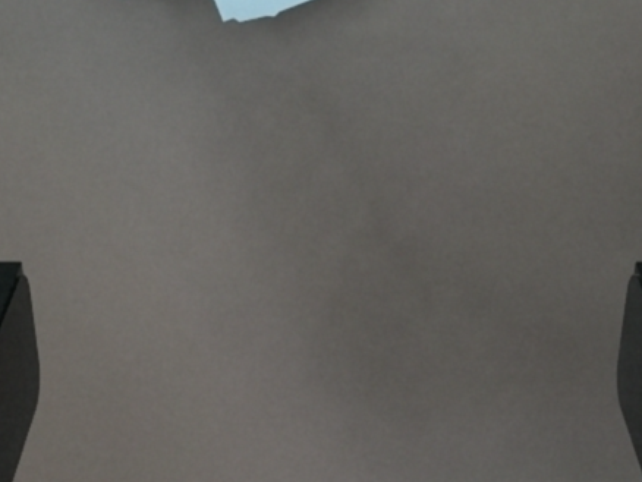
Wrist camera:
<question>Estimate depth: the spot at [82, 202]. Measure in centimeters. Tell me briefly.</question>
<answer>That's 38.6 centimeters.</answer>
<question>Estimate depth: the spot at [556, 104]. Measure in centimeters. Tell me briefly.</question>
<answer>That's 37.6 centimeters.</answer>
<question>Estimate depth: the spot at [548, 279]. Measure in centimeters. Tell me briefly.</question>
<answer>That's 39.4 centimeters.</answer>
